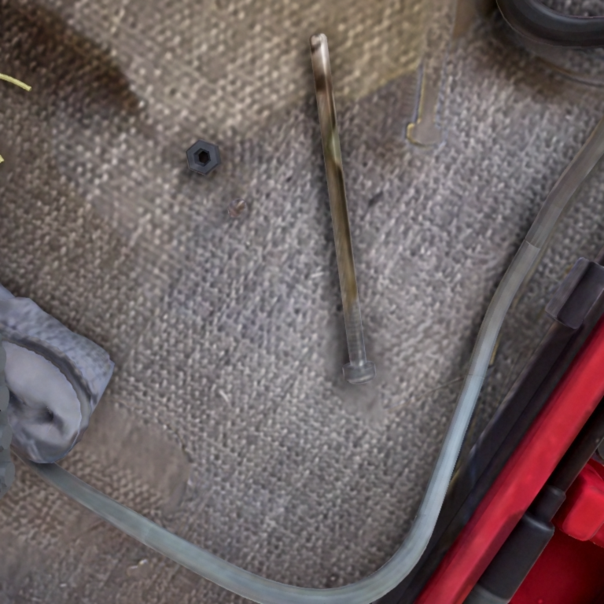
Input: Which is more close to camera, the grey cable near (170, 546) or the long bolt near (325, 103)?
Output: the grey cable
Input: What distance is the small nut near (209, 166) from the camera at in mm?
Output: 149 mm
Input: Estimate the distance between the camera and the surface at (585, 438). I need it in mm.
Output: 147 mm
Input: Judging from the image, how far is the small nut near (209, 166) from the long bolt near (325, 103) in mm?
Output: 27 mm
